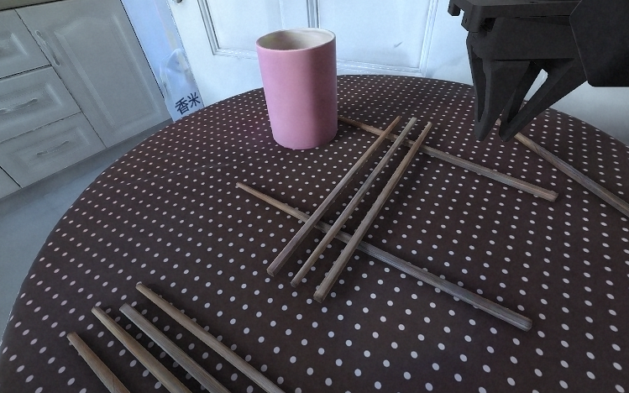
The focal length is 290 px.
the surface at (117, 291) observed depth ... 214 mm
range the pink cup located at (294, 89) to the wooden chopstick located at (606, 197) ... 294 mm
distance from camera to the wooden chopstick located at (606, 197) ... 244 mm
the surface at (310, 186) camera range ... 288 mm
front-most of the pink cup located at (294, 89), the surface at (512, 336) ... The surface at (512, 336)
